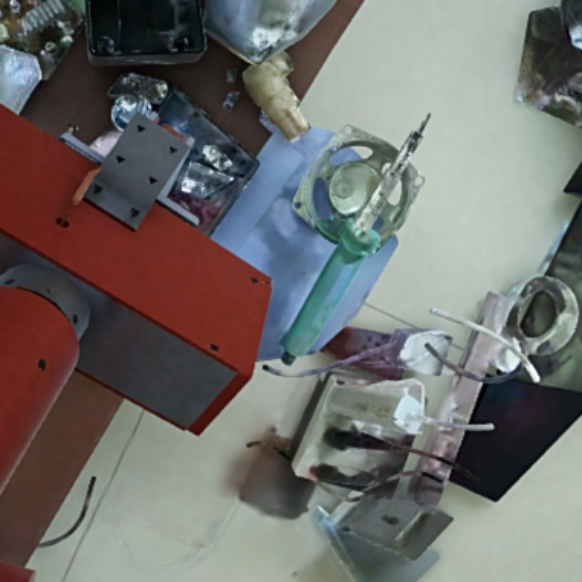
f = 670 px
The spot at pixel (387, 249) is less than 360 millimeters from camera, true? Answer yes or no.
no
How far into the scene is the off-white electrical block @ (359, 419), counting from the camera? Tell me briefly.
645 millimeters from the camera.
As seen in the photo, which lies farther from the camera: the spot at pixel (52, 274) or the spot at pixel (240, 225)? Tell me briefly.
The spot at pixel (240, 225) is farther.
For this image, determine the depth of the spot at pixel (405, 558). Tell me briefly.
732 millimeters or so.
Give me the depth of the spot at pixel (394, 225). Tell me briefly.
About 492 millimeters.
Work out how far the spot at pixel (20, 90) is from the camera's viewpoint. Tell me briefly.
Maybe 430 millimeters.
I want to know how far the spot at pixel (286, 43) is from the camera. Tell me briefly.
About 433 millimeters.
